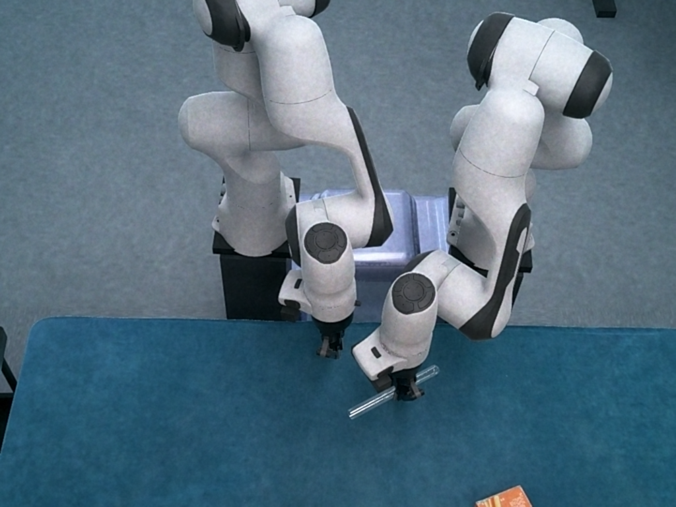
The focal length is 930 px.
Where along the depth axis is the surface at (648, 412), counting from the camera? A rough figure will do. 1.8 m
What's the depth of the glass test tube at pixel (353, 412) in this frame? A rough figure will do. 1.7 m
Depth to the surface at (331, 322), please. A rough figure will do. 1.6 m
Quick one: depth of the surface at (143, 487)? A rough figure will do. 1.7 m
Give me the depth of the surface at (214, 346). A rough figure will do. 1.8 m
